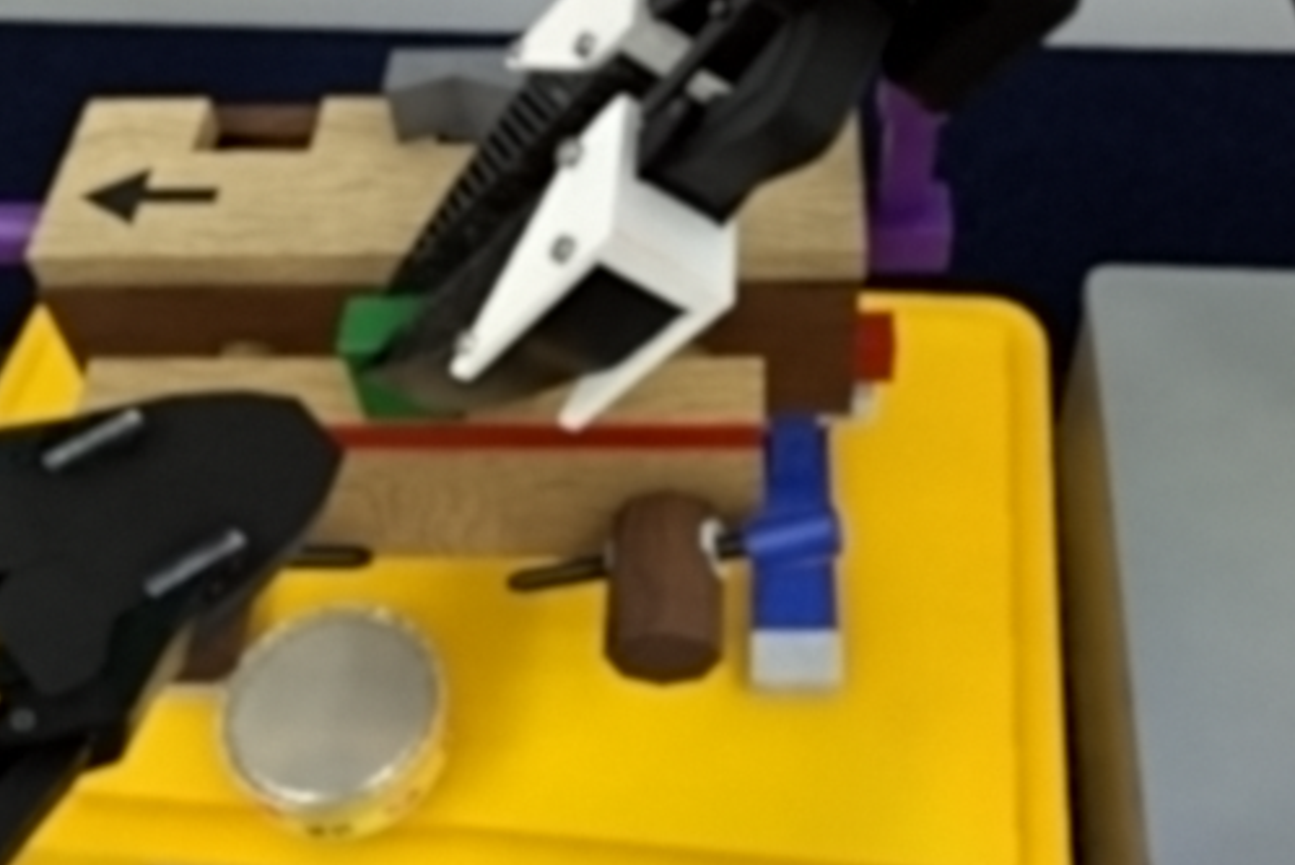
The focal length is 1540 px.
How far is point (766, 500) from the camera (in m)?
0.594
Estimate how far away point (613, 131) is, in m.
0.341
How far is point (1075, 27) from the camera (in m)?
1.039
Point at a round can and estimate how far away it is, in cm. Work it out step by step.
Location: (362, 739)
Edges: (273, 628), (407, 812)
Apparent span = sqrt((407 - 273)^2 + (812 - 628)^2) = 228 px
Physical span ≈ 8.0 cm
Distance from the camera = focal length * physical span / apparent span = 1540 * 8.0 / 228 = 54.0 cm
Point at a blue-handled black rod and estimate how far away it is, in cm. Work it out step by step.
Location: (792, 533)
Edges: (714, 550), (845, 528)
Apparent span = sqrt((845 - 714)^2 + (550 - 528)^2) = 133 px
Physical span ≈ 4.0 cm
Distance from the camera = focal length * physical span / apparent span = 1540 * 4.0 / 133 = 46.3 cm
